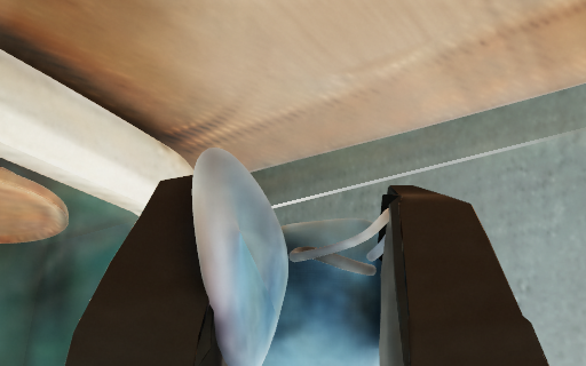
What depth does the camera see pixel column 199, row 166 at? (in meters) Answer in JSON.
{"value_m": 0.086}

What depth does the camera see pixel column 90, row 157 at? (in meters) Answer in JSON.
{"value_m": 0.210}

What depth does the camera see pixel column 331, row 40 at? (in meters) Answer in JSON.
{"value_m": 0.197}

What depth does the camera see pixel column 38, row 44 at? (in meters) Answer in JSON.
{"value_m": 0.200}

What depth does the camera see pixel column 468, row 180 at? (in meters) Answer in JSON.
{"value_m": 0.272}

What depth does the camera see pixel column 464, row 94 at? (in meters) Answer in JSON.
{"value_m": 0.226}

